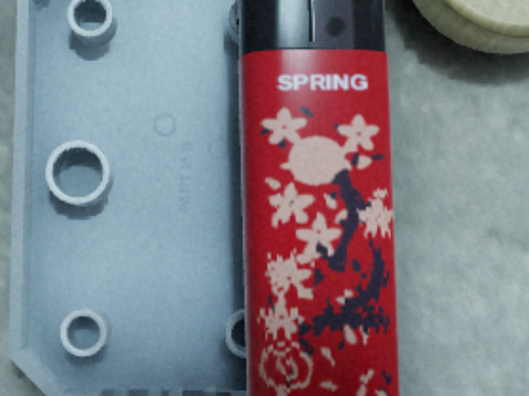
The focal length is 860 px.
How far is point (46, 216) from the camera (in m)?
0.130
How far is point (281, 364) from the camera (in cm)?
11.2
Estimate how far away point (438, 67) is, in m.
0.134
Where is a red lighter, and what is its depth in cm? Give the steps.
Pixel: (338, 61)
Endpoints: (242, 248), (394, 243)
Apparent span = √((394 − 242)² + (248 − 243)²) = 152 px
Physical span ≈ 2.0 cm
Depth = focal length × physical span / apparent span = 860 × 2.0 / 152 = 11.3 cm
